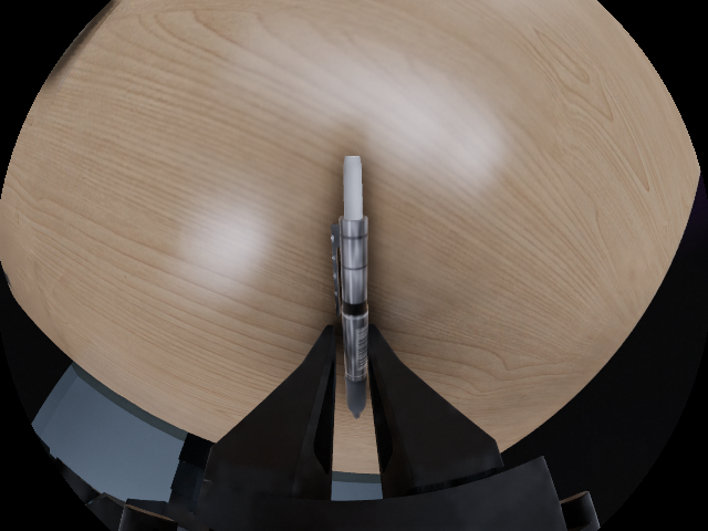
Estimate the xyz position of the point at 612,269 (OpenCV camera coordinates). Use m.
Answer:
(0.170, 0.003, 0.099)

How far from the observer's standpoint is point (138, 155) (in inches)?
2.67

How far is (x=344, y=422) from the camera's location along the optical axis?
5.95 inches

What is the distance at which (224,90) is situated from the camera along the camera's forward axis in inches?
2.42

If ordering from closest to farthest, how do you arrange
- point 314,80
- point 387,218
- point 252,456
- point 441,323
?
1. point 252,456
2. point 314,80
3. point 387,218
4. point 441,323

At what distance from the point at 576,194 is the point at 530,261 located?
0.042 metres

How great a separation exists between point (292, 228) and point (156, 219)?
2.48 inches

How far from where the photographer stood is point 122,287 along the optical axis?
97mm

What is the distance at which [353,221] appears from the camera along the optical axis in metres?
0.076

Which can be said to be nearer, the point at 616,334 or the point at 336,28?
the point at 336,28

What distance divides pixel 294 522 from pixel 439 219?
9.5 cm

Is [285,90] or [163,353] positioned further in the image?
[163,353]

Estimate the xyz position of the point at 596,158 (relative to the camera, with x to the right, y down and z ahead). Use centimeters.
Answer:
(11.7, -5.1, 7.0)

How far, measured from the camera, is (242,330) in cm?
10.9

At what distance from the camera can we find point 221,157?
7.3cm

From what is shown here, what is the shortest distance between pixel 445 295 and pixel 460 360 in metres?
0.049

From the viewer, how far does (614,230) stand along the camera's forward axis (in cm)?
8.7
